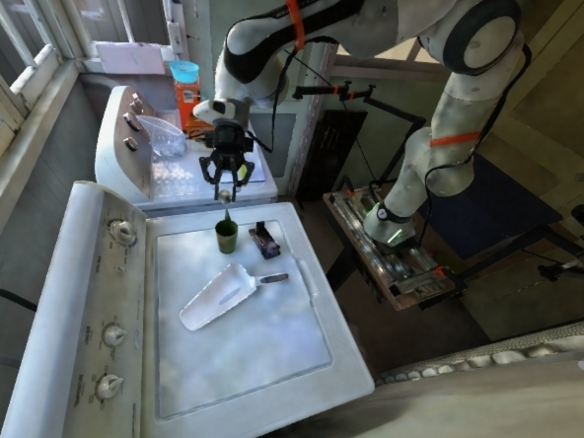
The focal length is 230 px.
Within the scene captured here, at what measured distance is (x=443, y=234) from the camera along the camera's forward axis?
3.660 feet

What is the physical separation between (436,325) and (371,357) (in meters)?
0.61

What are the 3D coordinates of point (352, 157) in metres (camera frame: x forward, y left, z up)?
(2.285, -0.522, 0.538)

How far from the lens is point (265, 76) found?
1.580ft

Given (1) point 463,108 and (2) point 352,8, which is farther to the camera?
(1) point 463,108

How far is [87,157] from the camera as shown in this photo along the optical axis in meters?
1.05

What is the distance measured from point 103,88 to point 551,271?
74.90 inches

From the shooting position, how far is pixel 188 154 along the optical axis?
1.04 metres

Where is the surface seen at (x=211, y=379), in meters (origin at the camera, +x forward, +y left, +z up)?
(0.487, 0.200, -0.391)

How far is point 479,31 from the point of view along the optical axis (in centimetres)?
44.5

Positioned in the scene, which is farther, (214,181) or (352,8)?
(214,181)

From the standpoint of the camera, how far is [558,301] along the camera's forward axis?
1.43m

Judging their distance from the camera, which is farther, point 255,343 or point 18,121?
point 18,121

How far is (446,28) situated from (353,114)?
1380mm

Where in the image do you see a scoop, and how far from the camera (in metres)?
(200,303), 0.581 metres

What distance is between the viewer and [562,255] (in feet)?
4.63

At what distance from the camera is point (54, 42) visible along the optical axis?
3.252 ft

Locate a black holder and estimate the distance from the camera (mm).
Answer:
(271, 252), 733 mm

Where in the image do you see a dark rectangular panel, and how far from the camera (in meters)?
(323, 177), 2.174 meters

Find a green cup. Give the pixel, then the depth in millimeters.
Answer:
[225,243], 672 millimeters

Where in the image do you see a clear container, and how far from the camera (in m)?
(164, 132), 0.994 m

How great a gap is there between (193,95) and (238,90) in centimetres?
63.4
